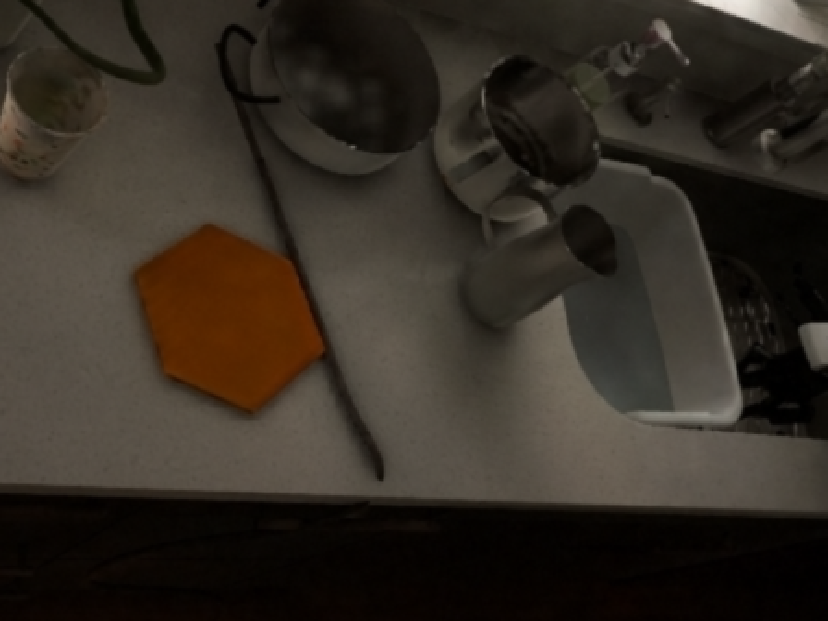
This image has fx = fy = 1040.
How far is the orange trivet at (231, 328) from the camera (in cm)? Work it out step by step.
True span ≈ 18.6 cm
Opposite edges: (194, 231), (261, 406)
Span in the image = sqrt((261 - 194)^2 + (406 - 231)^2) = 187 px
Depth = focal length * true span / span in the image = 1040 * 18.6 / 187 = 103.4 cm
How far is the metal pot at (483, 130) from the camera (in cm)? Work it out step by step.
True span ≈ 19.3 cm
Opposite edges: (459, 199), (574, 89)
Span in the image = sqrt((574 - 459)^2 + (199 - 89)^2) = 159 px
Depth = focal length * true span / span in the image = 1040 * 19.3 / 159 = 126.2 cm
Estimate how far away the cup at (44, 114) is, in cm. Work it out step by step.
True span ≈ 7.9 cm
Opposite edges: (7, 77), (75, 145)
Span in the image = sqrt((75 - 7)^2 + (145 - 77)^2) = 96 px
Depth = focal length * true span / span in the image = 1040 * 7.9 / 96 = 85.6 cm
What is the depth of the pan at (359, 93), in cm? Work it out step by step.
True span ≈ 21.8 cm
Opposite edges: (271, 12), (415, 146)
Span in the image = sqrt((415 - 271)^2 + (146 - 12)^2) = 197 px
Depth = focal length * true span / span in the image = 1040 * 21.8 / 197 = 115.1 cm
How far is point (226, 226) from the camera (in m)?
1.061
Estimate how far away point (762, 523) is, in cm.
155.3
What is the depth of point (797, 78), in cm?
140.5
